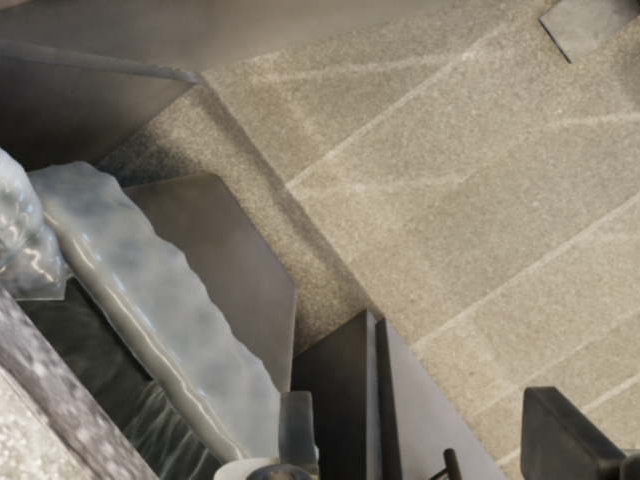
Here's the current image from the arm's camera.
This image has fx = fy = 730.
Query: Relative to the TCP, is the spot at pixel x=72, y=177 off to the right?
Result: Nope.
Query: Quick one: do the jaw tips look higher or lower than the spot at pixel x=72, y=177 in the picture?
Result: In the picture, the jaw tips appear lower than the spot at pixel x=72, y=177.
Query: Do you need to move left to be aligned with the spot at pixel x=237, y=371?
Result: Yep.
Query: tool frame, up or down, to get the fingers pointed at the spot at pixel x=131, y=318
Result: You'd move down.
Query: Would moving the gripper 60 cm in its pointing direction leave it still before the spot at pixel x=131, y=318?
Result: Nope.
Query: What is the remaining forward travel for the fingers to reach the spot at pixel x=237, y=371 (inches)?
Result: Roughly 13.4 in.
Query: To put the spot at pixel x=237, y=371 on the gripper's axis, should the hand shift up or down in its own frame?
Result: It's down.
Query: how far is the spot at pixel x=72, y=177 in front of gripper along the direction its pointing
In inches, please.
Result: The spot at pixel x=72, y=177 is 15.0 in ahead.
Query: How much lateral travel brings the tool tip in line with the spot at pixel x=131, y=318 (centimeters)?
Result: Probably 12.1 cm left.
